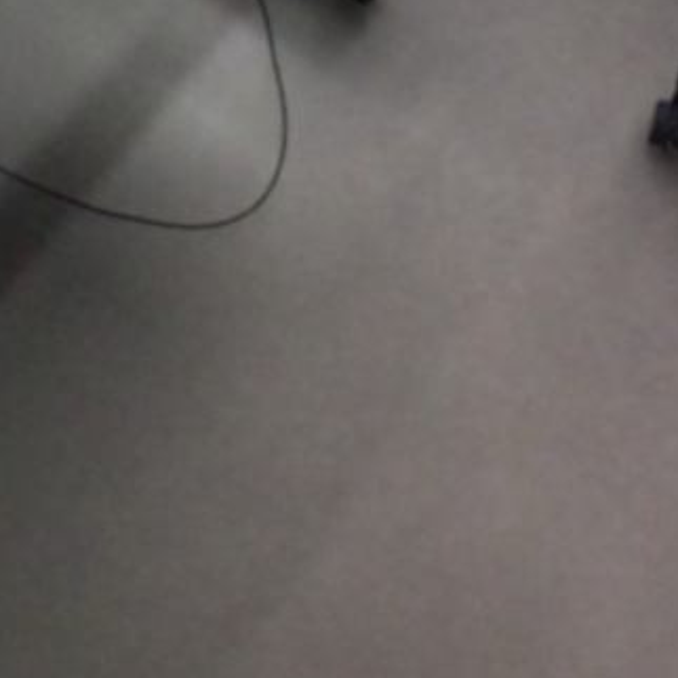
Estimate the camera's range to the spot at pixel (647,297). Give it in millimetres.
977mm
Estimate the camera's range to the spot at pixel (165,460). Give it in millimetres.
938mm
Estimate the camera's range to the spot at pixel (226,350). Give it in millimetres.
968mm
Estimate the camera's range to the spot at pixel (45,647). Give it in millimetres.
891mm
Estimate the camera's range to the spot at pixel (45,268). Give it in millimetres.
995mm
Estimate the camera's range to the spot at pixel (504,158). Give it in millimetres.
1022mm
